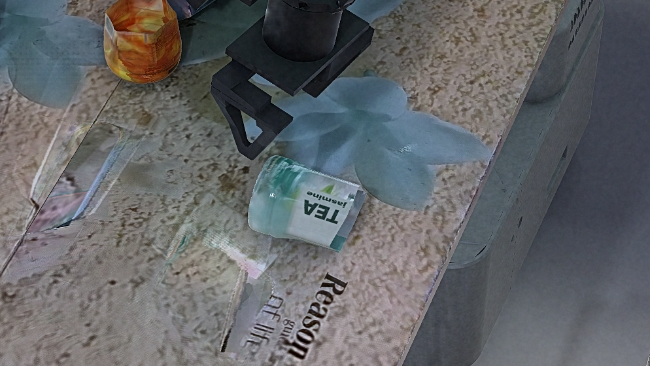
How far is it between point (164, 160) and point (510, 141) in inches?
32.28

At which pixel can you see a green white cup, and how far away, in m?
(300,192), 2.042 m

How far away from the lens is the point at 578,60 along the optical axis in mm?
2977

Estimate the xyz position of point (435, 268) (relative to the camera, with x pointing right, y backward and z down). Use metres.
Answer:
(0.091, -2.069, 0.071)

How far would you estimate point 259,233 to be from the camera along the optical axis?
2.09 metres

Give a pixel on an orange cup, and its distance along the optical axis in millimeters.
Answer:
(152, 39), 2165 millimeters

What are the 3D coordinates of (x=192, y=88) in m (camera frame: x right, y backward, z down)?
(-0.116, -2.204, -0.083)

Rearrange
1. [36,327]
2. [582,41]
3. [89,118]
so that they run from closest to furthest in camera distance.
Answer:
[36,327], [89,118], [582,41]

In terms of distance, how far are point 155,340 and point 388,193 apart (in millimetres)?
249

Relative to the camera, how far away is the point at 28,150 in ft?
7.05

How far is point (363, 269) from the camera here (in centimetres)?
206.7

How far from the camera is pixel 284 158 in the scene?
2068 mm

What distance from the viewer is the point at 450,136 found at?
2.17m

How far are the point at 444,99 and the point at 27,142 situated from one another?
364mm

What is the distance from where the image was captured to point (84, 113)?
218.1 cm

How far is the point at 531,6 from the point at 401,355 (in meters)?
0.43

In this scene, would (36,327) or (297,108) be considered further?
(297,108)

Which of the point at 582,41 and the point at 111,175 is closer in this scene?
the point at 111,175

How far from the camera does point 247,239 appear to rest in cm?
208.6
